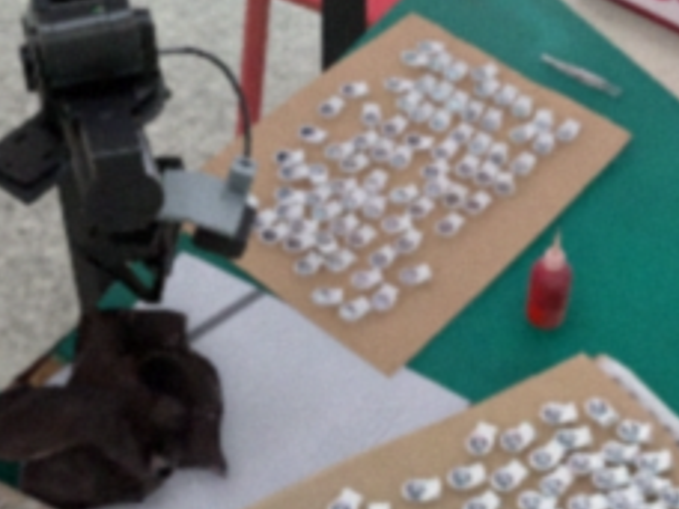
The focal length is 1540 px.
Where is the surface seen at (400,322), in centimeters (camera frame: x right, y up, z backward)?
(5.8, -6.5, -146.4)

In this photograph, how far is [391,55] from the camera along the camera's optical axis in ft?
5.601

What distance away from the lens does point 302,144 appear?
161.6 centimetres

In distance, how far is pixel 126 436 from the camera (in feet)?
4.400

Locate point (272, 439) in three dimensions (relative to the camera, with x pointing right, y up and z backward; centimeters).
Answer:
(-5.9, -16.3, -137.5)

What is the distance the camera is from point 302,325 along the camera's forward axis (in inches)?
57.52

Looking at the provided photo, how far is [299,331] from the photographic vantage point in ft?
4.778

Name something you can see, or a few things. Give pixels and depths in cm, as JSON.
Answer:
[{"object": "dark brown cloth", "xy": [114, 400], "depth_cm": 134.7}, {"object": "brown cardboard sheet", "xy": [385, 334], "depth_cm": 145.4}]

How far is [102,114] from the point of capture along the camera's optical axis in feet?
3.630

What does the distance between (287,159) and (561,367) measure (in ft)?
1.363

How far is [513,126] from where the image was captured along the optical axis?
163.9 cm

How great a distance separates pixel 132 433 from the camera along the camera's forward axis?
134.3 cm
